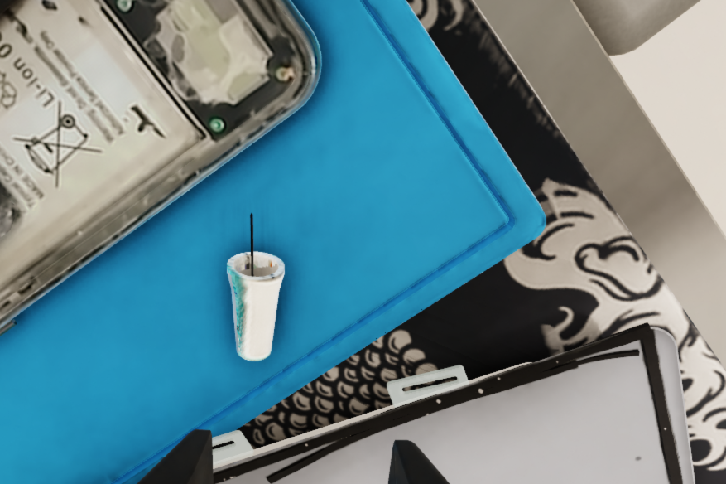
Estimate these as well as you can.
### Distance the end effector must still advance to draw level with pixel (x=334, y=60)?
2 in

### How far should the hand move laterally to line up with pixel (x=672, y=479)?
3 in to the right

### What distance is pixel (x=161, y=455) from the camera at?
7 in

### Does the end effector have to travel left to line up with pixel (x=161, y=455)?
Yes

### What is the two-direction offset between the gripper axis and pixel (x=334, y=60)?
0 in to the right, then 2 in up

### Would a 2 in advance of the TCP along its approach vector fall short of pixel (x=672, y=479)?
No

